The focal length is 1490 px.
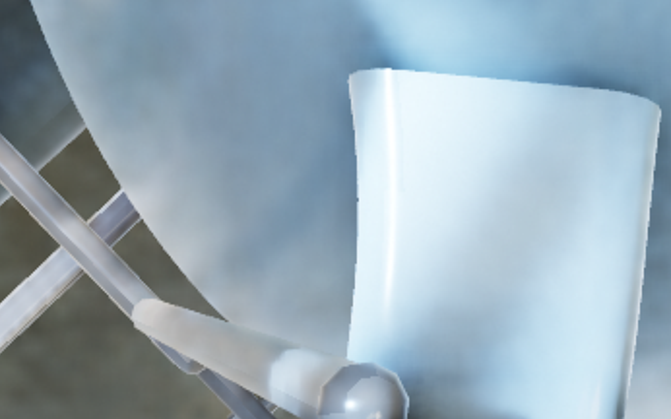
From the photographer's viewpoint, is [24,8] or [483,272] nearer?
[483,272]

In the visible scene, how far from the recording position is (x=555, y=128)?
0.233ft

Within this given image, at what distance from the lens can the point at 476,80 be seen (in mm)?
72

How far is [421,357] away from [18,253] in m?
0.40

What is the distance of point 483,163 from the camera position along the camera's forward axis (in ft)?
0.23

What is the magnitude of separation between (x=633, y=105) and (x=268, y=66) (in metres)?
0.02

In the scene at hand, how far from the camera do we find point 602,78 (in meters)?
0.07

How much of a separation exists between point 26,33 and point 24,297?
0.190ft

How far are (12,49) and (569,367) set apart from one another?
141 mm

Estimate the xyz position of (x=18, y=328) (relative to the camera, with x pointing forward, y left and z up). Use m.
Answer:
(0.150, 0.032, -0.012)

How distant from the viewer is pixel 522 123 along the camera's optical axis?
0.07 m

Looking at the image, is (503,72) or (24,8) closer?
(503,72)

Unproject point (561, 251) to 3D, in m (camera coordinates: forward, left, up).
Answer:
(0.070, -0.011, -0.002)

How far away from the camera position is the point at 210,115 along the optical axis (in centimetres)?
8.8

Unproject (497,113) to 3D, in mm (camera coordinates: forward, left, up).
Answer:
(72, -8, 5)

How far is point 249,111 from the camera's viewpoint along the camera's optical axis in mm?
85

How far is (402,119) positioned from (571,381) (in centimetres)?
1.5

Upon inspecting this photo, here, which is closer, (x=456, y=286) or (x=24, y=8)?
(x=456, y=286)

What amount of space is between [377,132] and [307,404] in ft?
0.05

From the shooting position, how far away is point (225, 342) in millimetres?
89

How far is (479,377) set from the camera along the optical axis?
7.0cm
